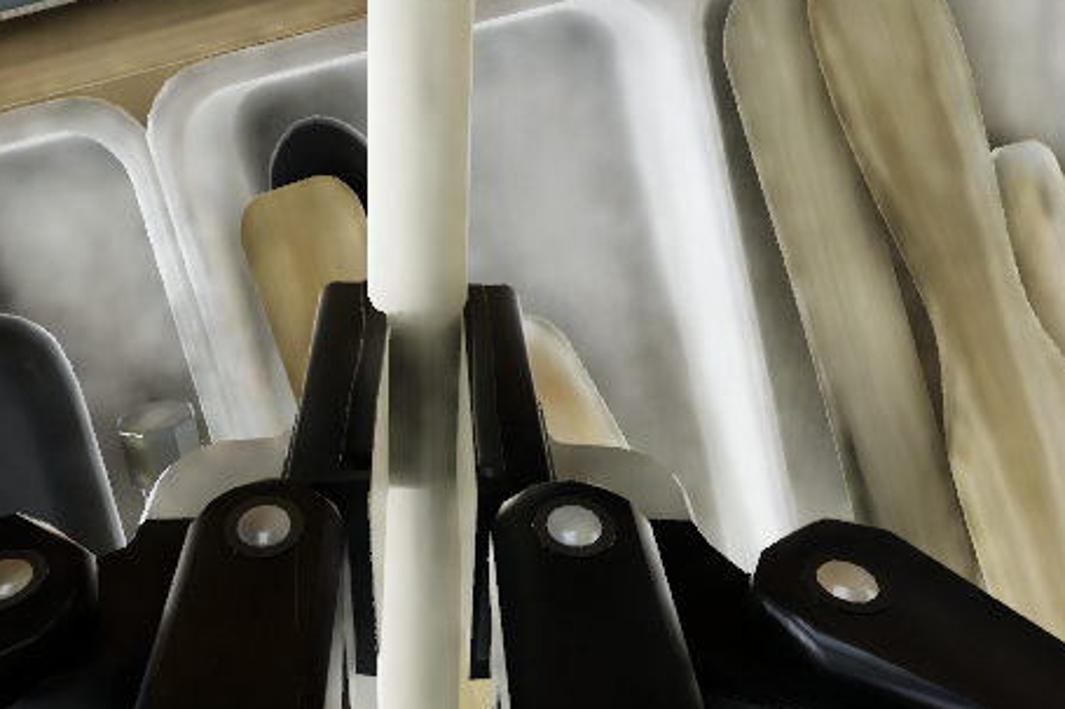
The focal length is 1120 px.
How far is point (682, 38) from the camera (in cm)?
18.8
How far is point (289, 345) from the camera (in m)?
0.210
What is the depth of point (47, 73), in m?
0.148
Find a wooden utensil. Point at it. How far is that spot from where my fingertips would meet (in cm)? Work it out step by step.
Where the fingertips would meet: at (419, 356), depth ≈ 12.9 cm
Wooden utensil: at (892, 422), depth ≈ 23.2 cm
Ahead = object depth − fingertip depth = 23.2 − 12.9 = 10.3 cm
Right of the fingertips ≈ 9.8 cm
Down from the fingertips ≈ 2.4 cm
Total distance = √(ahead² + right² + down²) = √(10.3² + 9.8² + 2.4²) = 14.4 cm
